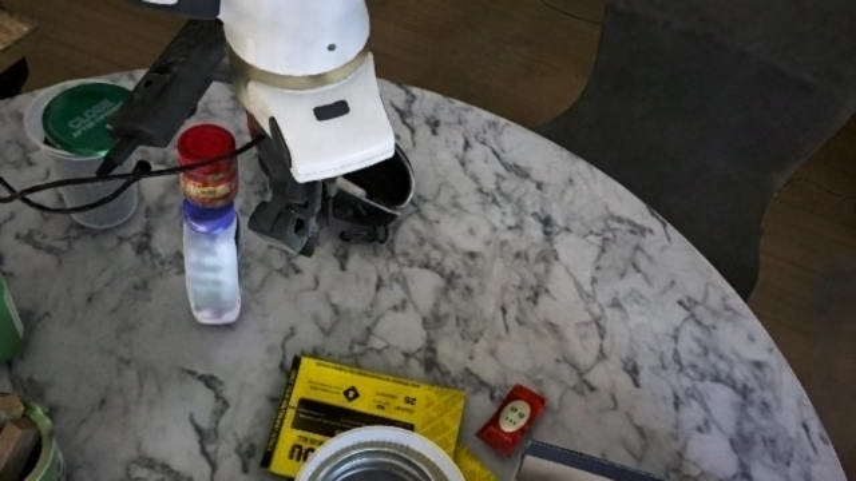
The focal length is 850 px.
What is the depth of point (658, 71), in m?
1.442
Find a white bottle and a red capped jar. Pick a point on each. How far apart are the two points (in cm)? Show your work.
White bottle: at (216, 298), depth ~ 73.2 cm
Red capped jar: at (224, 183), depth ~ 66.8 cm
Offset in the image plane ~ 9.7 cm
Depth offset = 73.2 - 66.8 = 6.4 cm
Distance = sqrt(offset in the image plane**2 + depth offset**2) = sqrt(9.7**2 + 6.4**2) = 11.6 cm
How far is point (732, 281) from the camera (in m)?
1.279
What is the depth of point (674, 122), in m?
1.457
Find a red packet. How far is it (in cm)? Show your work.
Position in the image: (502, 436)
Opposite edges: (497, 409), (526, 428)
Size in pixels = sqrt((526 - 497)**2 + (428 - 409)**2) = 35 px
Real size ~ 3.1 cm
Depth = focal length * real size / size in pixels = 850 * 3.1 / 35 = 75.3 cm
